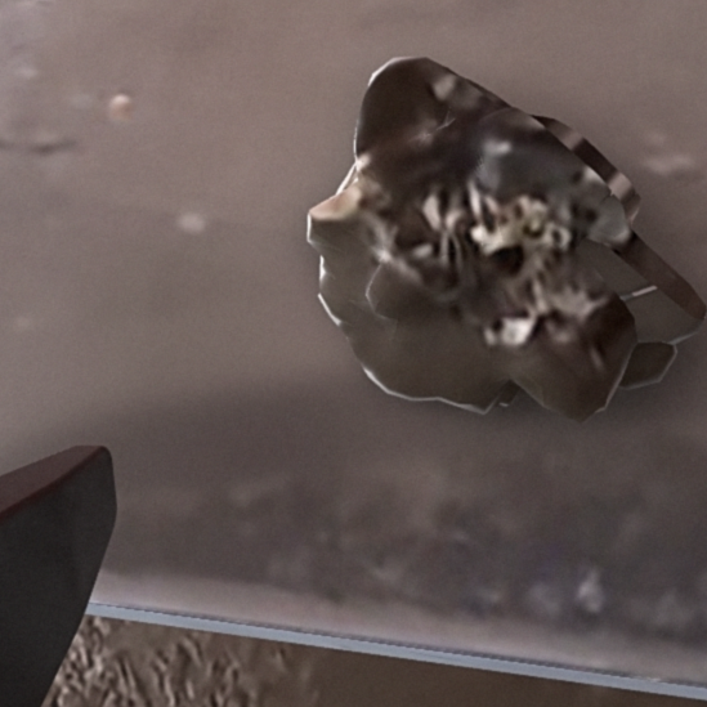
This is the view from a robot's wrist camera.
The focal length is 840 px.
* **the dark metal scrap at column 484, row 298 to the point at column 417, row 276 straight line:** 1.9 cm
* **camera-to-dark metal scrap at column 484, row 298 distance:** 22.5 cm
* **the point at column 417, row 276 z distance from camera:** 22.3 cm
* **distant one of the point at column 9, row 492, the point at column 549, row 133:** the point at column 549, row 133
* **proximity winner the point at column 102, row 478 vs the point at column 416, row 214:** the point at column 102, row 478
